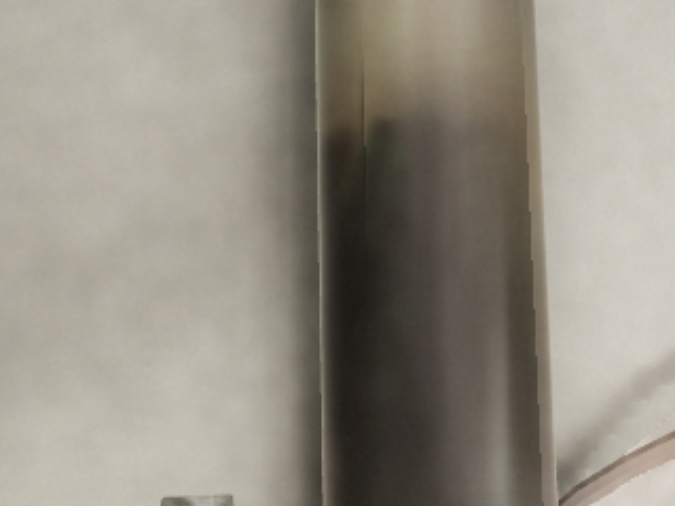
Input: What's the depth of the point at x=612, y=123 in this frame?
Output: Along the camera's viewing axis, the point at x=612, y=123 is 12.8in out.
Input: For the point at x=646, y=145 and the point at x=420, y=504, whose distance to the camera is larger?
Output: Comparing the point at x=420, y=504 and the point at x=646, y=145, the more distant object is the point at x=646, y=145.
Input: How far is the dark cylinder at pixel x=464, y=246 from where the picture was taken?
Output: The dark cylinder at pixel x=464, y=246 lies at roughly 10.7in from the camera.
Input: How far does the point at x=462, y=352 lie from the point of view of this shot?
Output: Looking through the camera, the point at x=462, y=352 is about 10.6in away.
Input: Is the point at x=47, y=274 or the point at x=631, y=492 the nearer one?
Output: Of the point at x=47, y=274 and the point at x=631, y=492, the shallower in depth is the point at x=47, y=274.
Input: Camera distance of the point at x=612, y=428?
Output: From the look of it, the point at x=612, y=428 is 12.4in from the camera.
